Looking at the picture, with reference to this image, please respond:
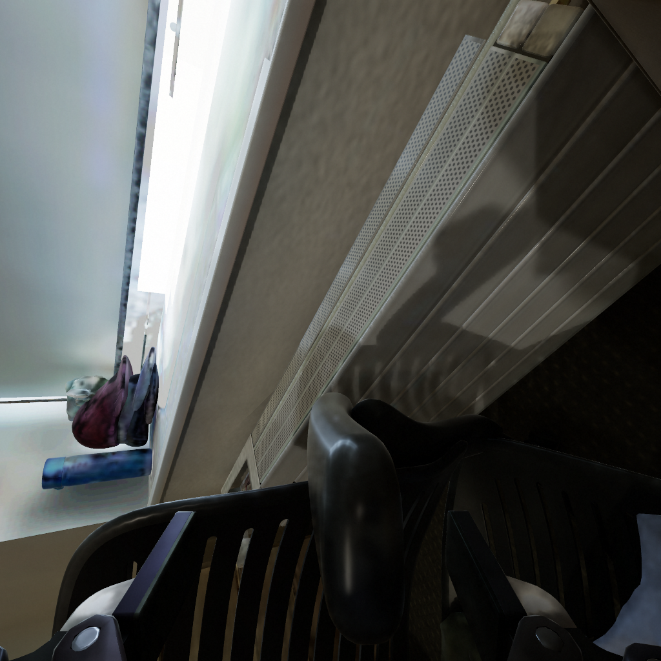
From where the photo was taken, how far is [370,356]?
45.1cm

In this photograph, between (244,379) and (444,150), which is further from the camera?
(244,379)

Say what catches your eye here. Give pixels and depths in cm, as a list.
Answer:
- cap [137,399]: 82.2 cm
- blue bottle [64,466]: 79.6 cm

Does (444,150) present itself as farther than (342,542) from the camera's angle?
Yes

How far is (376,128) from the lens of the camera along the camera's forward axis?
372 mm

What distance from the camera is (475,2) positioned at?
1.044 ft

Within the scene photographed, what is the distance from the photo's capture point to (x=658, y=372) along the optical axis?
0.632 metres

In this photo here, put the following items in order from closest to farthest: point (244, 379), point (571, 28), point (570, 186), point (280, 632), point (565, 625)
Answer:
point (565, 625) < point (571, 28) < point (280, 632) < point (570, 186) < point (244, 379)

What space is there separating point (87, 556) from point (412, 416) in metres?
0.527

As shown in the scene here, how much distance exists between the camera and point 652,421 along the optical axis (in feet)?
2.079

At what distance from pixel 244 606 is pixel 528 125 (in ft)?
1.519

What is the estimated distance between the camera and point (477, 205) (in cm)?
32.0

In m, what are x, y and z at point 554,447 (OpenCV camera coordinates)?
(0.489, 0.255, 0.739)

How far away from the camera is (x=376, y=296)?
1.336 ft

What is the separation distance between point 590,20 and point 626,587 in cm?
46.6

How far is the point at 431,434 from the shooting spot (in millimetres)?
324

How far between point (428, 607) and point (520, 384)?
2.486 ft

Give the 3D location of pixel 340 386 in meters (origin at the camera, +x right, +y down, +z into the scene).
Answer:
(0.014, 0.079, 0.482)
